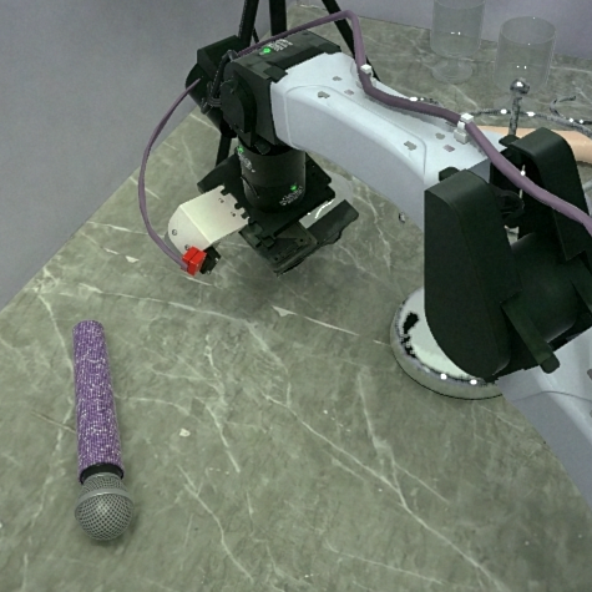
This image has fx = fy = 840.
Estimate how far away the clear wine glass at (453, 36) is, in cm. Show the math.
True span ≈ 6.7 cm
Opposite edges: (430, 35), (480, 39)
Span in pixels = √((480 - 430)² + (39 - 35)²) = 50 px
Depth = focal length × true span / span in pixels = 840 × 6.7 / 50 = 112.6 cm
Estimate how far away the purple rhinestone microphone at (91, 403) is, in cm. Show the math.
True span ≈ 3.7 cm
Opposite edges: (75, 404), (114, 402)
Span in pixels = √((114 - 75)² + (404 - 402)²) = 39 px
Depth = focal length × true span / span in pixels = 840 × 3.7 / 39 = 79.7 cm
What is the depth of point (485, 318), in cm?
47.4
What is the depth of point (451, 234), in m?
0.46
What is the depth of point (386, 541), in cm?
70.0
